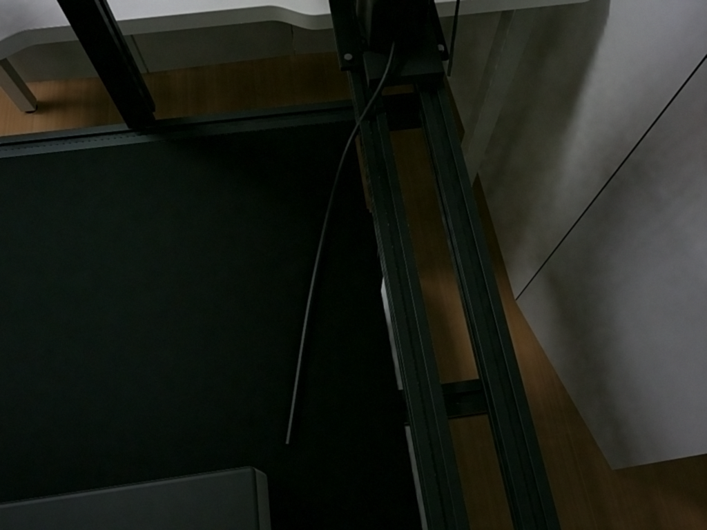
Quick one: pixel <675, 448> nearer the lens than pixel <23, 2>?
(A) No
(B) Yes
A
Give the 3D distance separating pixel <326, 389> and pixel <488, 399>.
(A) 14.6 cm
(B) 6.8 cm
A
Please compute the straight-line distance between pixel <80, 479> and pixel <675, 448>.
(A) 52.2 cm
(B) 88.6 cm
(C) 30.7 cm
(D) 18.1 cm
B
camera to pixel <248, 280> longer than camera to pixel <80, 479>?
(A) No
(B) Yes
B
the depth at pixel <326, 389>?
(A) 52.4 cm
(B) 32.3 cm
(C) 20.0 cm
A
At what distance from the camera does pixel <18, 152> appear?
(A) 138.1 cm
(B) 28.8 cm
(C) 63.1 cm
C
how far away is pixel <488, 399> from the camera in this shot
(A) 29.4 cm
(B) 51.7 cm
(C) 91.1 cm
B
